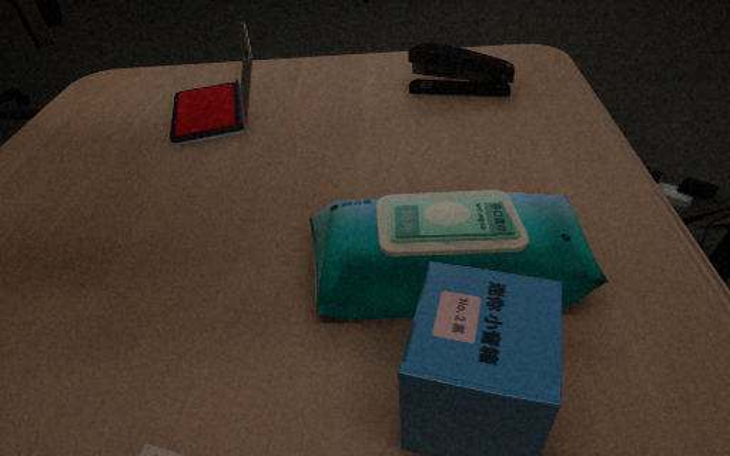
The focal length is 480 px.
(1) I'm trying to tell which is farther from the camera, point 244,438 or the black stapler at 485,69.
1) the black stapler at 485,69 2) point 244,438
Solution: 1) the black stapler at 485,69
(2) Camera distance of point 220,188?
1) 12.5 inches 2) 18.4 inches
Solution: 2) 18.4 inches
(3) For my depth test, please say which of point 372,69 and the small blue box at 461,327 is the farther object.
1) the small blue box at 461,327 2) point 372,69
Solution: 2) point 372,69
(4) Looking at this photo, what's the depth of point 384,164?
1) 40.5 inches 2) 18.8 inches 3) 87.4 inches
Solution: 2) 18.8 inches
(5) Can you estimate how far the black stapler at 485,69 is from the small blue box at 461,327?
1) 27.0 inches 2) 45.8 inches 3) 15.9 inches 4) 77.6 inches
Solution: 3) 15.9 inches
